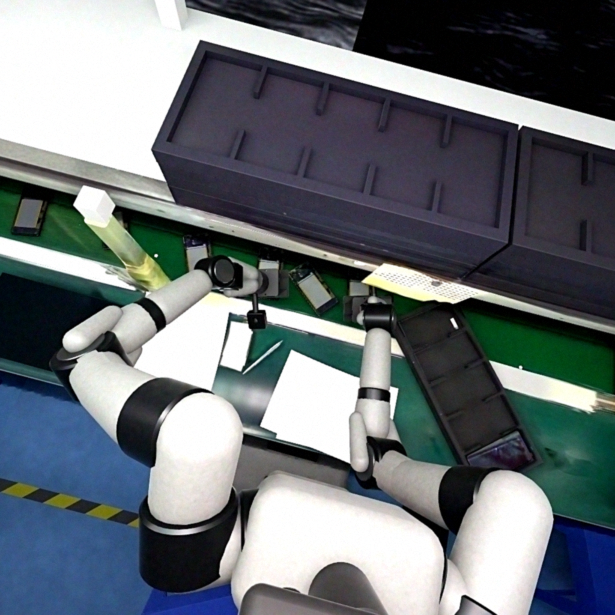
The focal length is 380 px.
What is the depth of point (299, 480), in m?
0.448
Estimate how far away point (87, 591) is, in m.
1.435
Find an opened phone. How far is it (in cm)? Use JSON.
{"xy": [38, 205], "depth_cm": 108.5}
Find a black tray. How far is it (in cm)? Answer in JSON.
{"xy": [442, 373], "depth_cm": 101.5}
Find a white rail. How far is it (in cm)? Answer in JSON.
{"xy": [576, 400], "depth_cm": 104.1}
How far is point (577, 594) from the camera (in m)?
1.227
